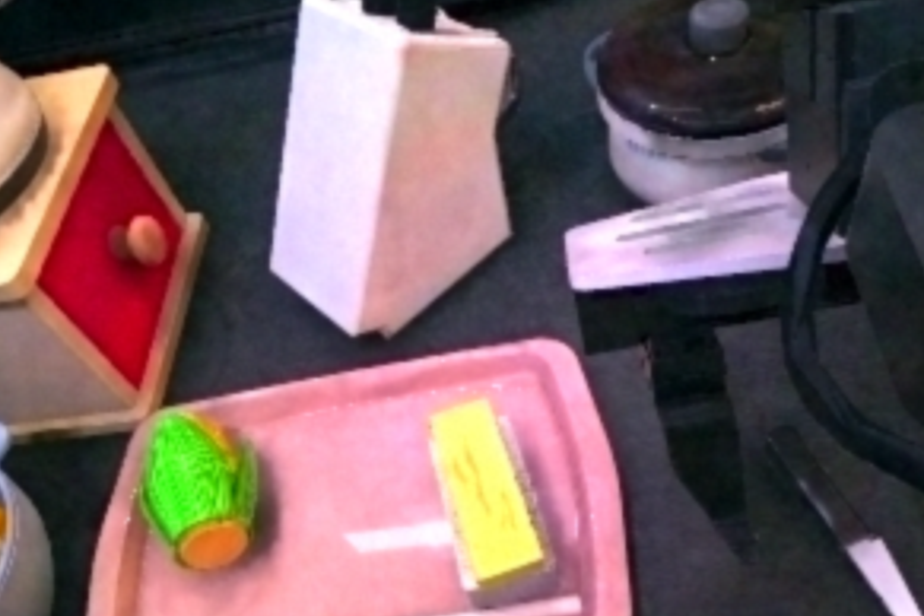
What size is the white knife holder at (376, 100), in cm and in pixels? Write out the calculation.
Physical span ≈ 13.3 cm
Opposite edges: (380, 329), (415, 35)
Apparent span = √((415 - 380)² + (329 - 35)²) = 296 px
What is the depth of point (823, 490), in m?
0.292
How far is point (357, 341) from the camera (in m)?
0.395
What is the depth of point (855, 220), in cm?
12.9
